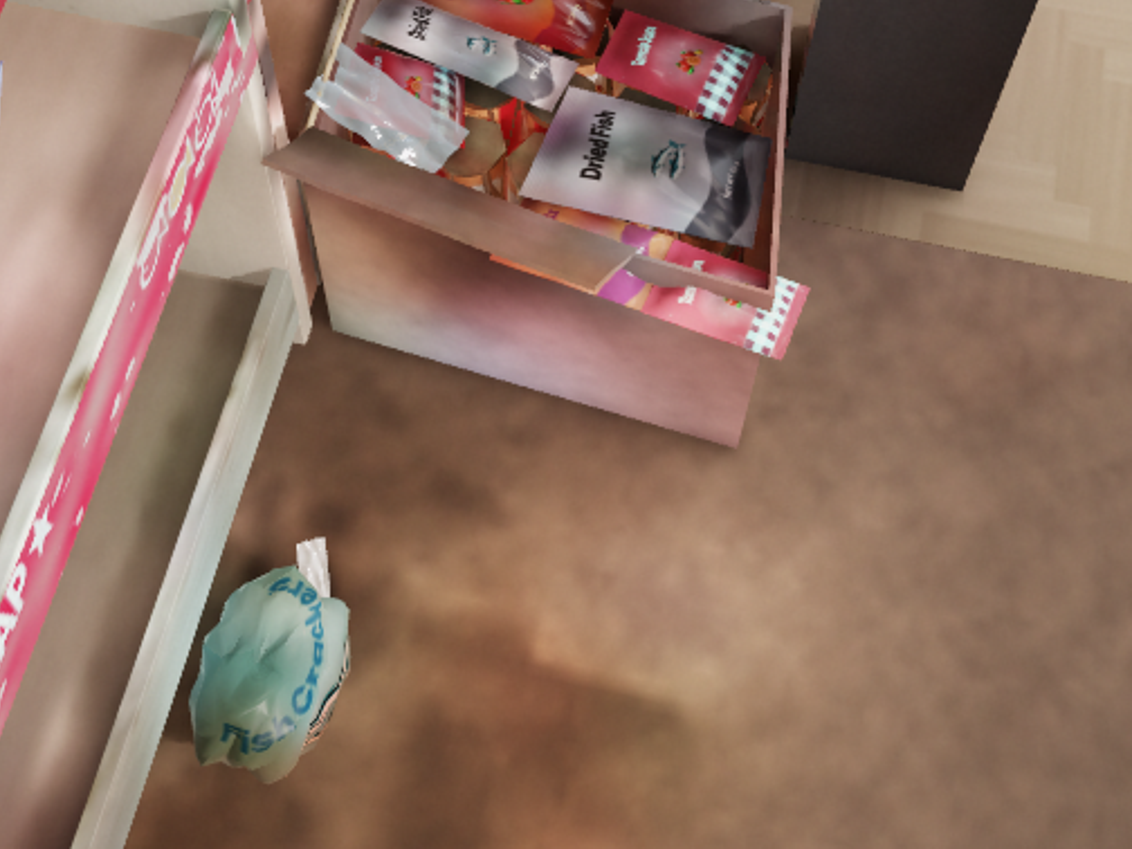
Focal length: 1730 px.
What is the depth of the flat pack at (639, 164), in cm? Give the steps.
Real size ≈ 14.5 cm
Edge pixels: (543, 140), (761, 195)
Size in pixels = √((761 - 543)² + (195 - 140)²) = 225 px
Depth = focal length · real size / size in pixels = 1730 · 14.5 / 225 = 111.5 cm
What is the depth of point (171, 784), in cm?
111.1
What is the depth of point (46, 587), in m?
0.82
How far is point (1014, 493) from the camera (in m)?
1.23
